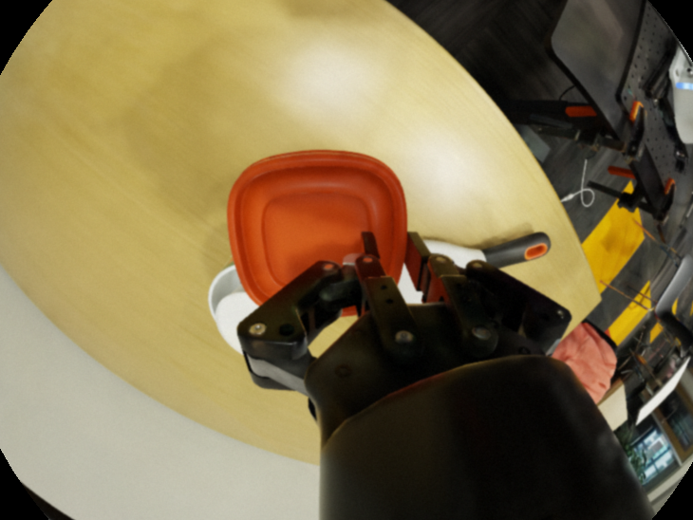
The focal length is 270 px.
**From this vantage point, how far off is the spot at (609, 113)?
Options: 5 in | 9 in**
9 in

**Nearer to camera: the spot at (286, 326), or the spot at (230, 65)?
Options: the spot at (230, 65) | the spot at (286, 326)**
the spot at (286, 326)

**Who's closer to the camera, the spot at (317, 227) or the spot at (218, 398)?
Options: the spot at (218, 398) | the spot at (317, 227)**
the spot at (317, 227)

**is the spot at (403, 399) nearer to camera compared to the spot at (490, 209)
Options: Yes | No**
Yes

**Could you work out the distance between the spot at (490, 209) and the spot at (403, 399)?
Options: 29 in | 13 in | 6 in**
13 in

